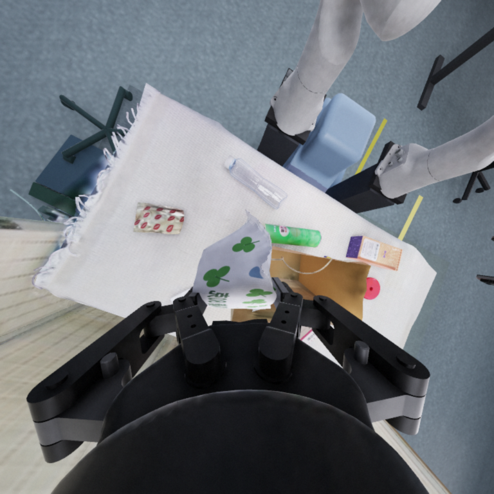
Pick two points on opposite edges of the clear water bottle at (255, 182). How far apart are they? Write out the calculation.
Physical span ≈ 21.4 cm
Endpoints: (230, 163), (283, 203)
Apparent span = √((283 − 230)² + (203 − 163)²) = 66 px
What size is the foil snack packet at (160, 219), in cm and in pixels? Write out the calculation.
Physical span ≈ 14.4 cm
Endpoints: (135, 216), (183, 223)
Apparent span = √((183 − 135)² + (223 − 216)²) = 49 px
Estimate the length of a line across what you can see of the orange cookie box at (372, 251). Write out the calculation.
Physical span ≈ 20.7 cm
Endpoints: (348, 244), (400, 260)
Apparent span = √((400 − 348)² + (260 − 244)²) = 54 px
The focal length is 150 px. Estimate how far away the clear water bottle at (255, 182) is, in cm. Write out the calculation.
Distance = focal length × physical span / apparent span = 150 × 21.4 / 66 = 48.6 cm
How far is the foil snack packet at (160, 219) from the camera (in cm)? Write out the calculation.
Distance = focal length × physical span / apparent span = 150 × 14.4 / 49 = 44.1 cm
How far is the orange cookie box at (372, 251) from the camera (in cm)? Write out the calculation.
Distance = focal length × physical span / apparent span = 150 × 20.7 / 54 = 57.5 cm
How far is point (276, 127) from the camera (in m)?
0.546
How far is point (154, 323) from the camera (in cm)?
9.5
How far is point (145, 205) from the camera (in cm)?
46.5
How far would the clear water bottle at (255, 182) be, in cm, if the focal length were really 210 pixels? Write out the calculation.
Distance = focal length × physical span / apparent span = 210 × 21.4 / 66 = 68.1 cm
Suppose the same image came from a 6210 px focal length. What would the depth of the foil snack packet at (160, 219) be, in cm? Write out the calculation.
Distance = focal length × physical span / apparent span = 6210 × 14.4 / 49 = 1825.0 cm
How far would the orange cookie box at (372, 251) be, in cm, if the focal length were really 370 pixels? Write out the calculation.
Distance = focal length × physical span / apparent span = 370 × 20.7 / 54 = 141.8 cm
